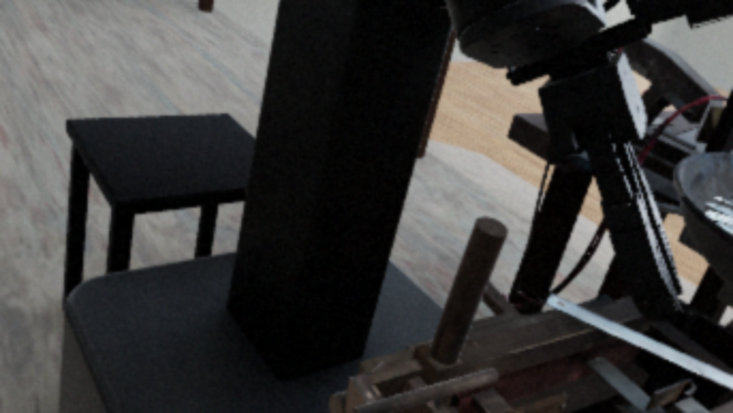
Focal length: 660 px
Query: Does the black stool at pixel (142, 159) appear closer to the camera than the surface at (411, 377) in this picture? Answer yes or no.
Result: No.
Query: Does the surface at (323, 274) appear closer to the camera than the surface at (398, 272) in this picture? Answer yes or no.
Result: Yes.
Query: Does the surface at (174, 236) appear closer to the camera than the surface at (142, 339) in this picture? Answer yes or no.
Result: No.
